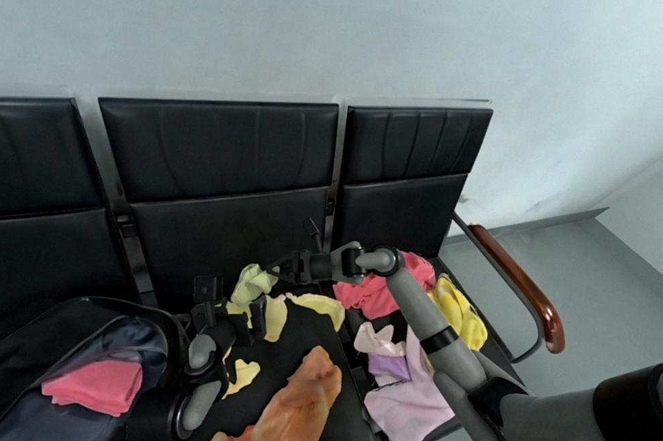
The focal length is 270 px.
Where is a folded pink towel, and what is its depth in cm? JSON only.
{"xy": [82, 385], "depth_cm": 58.6}
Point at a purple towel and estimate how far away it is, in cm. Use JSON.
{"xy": [400, 366], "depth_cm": 76.3}
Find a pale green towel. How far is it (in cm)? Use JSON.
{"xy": [246, 285], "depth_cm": 60.4}
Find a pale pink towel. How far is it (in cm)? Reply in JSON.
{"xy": [364, 335], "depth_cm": 82.5}
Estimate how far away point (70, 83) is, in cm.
51.0
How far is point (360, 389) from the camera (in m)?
1.141
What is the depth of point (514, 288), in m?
0.879
